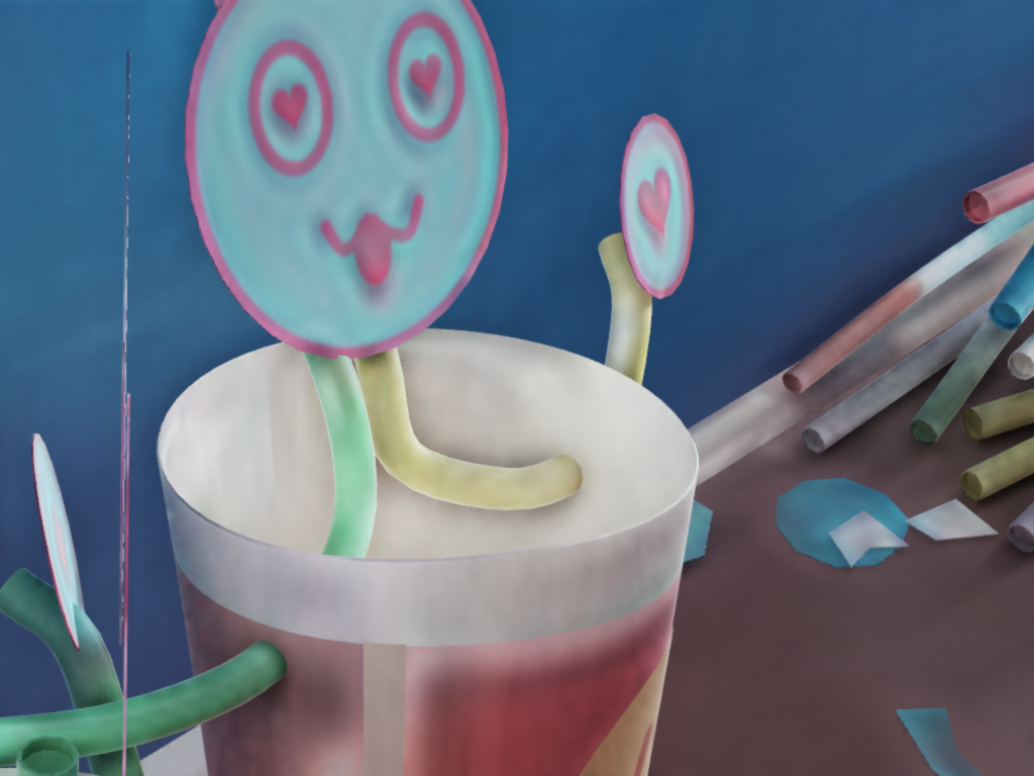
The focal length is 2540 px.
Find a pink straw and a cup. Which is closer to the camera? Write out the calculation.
Pink straw: at (983, 200), depth ≈ 48.7 cm
Cup: at (409, 561), depth ≈ 30.6 cm
Comparison: 30.6 < 48.7
Closer: cup
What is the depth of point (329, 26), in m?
0.323
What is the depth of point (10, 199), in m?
0.329
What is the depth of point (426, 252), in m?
0.340
